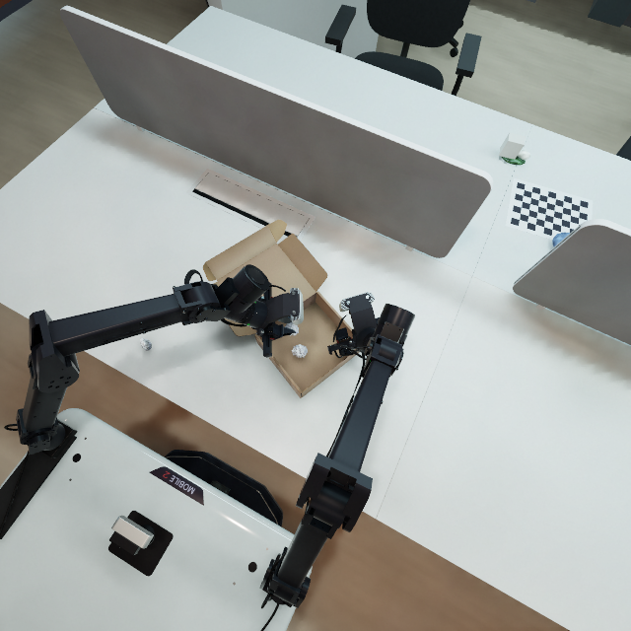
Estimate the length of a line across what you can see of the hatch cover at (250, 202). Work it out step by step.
Real size ≈ 37.2 cm
Opposite edges: (201, 180), (303, 227)
Size in the image = sqrt((303 - 201)^2 + (227 - 180)^2) = 112 px
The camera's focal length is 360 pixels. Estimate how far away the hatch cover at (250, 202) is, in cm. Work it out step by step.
Depth = focal length * real size / size in the image = 360 * 37.2 / 112 = 119.6 cm
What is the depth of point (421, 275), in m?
1.06
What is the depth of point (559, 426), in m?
0.91
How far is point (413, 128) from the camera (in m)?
1.30
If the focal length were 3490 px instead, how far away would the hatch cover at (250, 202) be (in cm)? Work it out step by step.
Depth = focal length * real size / size in the image = 3490 * 37.2 / 112 = 1159.2 cm
